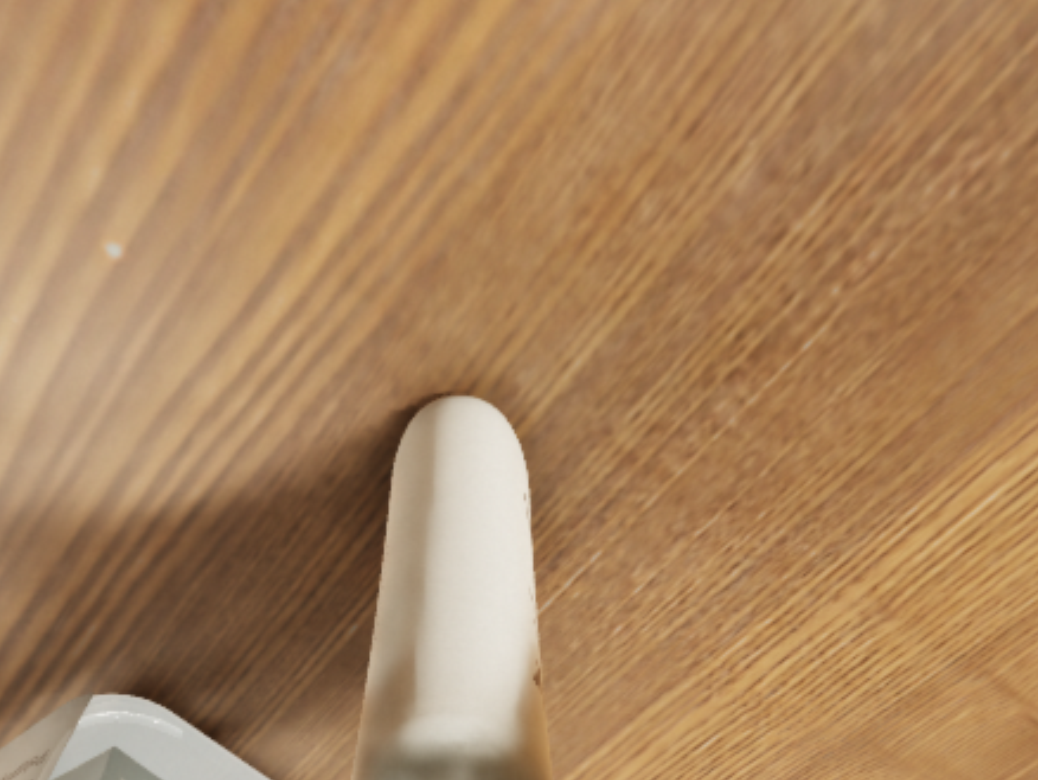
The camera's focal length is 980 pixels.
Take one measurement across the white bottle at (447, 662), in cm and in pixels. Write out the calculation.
Actual size ≈ 2.6 cm
Opposite edges: (369, 662), (539, 662)
Apparent size = 539 - 369 = 170 px
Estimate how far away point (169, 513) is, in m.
0.221
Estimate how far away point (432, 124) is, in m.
0.169
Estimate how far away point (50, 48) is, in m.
0.161
